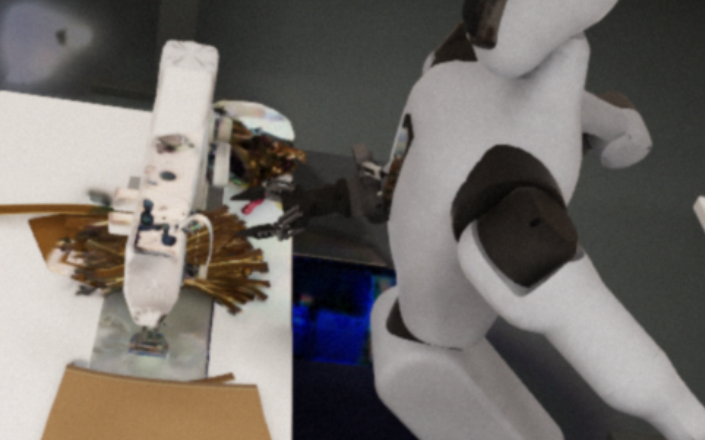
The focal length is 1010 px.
[request] What's the 3D distance the surface at [369, 266] to the surface at [163, 158]? Roughly is fine.
[reply] roughly 0.9 meters
[request] How far is the white sewing machine at [177, 145] from me, looking through this camera? Roughly is fine.
[reply] roughly 1.6 meters
[request] In terms of distance to the camera, which is greater: the surface at [44, 132] or the surface at [426, 222]?
[reply] the surface at [44, 132]
[request] Which one is closer to the lens, the surface at [454, 164] or the surface at [214, 410], in this image?
[reply] the surface at [454, 164]
[request] How much distance separates the camera from the surface at [531, 136]? Roughly is fine.
[reply] roughly 1.2 meters
[request] Now find how far the surface at [426, 222] is from the white sewing machine at [177, 145]. Roughly is fine.
[reply] roughly 0.5 meters
[request] Is the surface at [163, 158] further away from the camera than the surface at [369, 266]? (yes/no)
[reply] no
